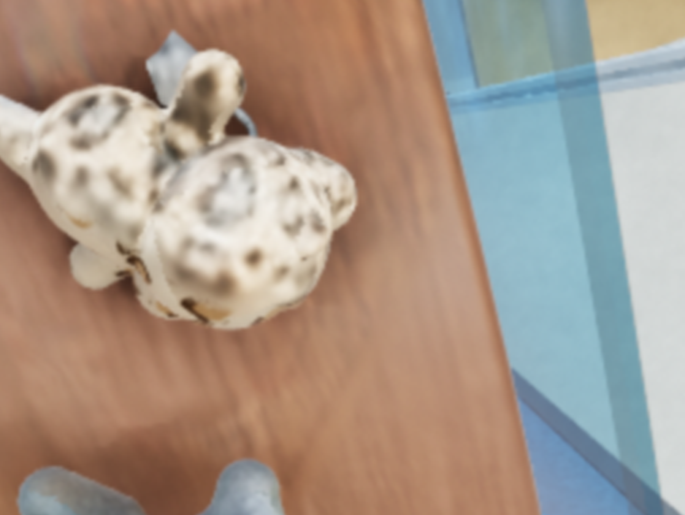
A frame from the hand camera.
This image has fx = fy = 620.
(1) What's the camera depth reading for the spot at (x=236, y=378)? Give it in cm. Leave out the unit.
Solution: 13.5
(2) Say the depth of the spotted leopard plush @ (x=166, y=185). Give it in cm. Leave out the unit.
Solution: 10.2
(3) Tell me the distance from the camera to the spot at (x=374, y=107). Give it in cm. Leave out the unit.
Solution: 13.3
